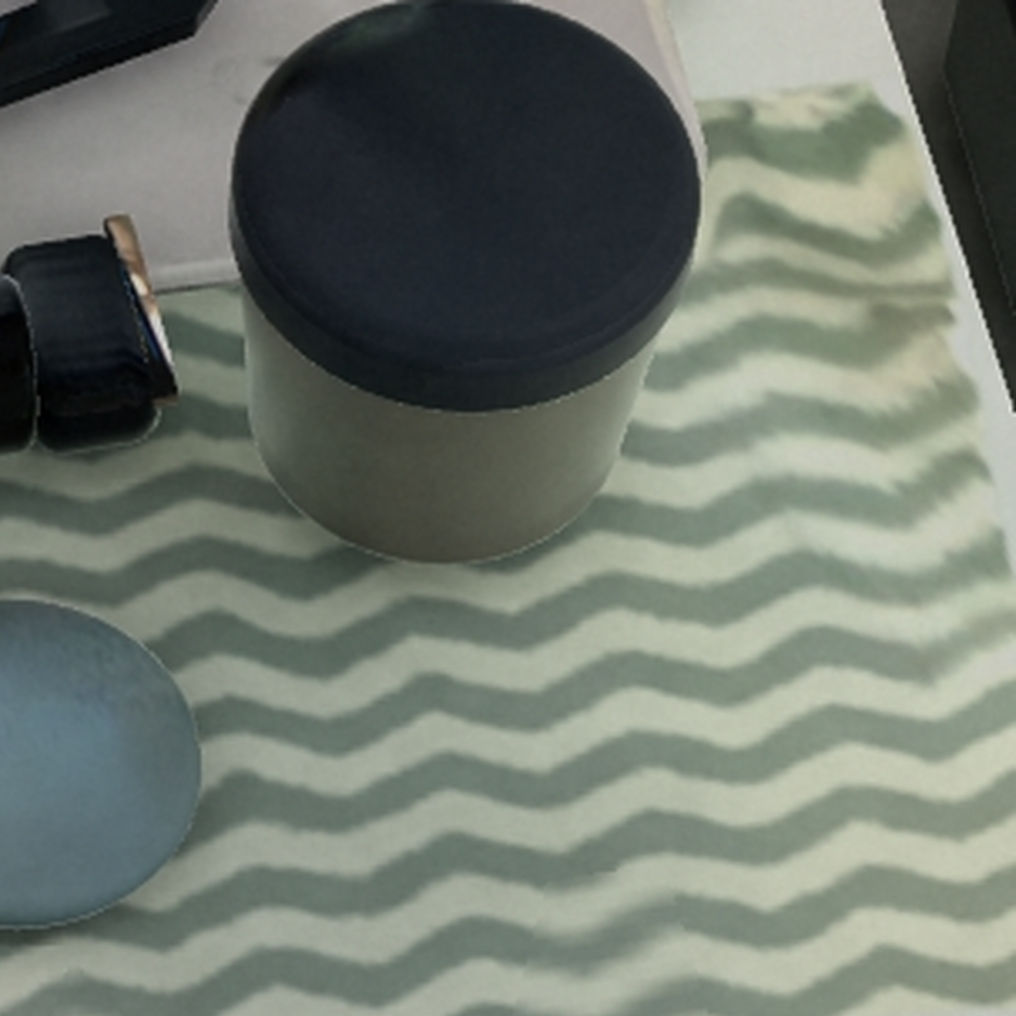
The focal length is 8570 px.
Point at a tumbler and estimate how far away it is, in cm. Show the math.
Pixel: (340, 450)
Edges: (248, 413), (616, 457)
Span in the image = √((616 − 248)² + (457 − 413)²) = 371 px
Real span ≈ 6.7 cm
Depth = focal length × real span ÷ span in the image = 8570 × 6.7 ÷ 371 = 154.8 cm
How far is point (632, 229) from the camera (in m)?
1.498
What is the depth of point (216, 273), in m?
1.586
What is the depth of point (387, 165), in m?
1.505
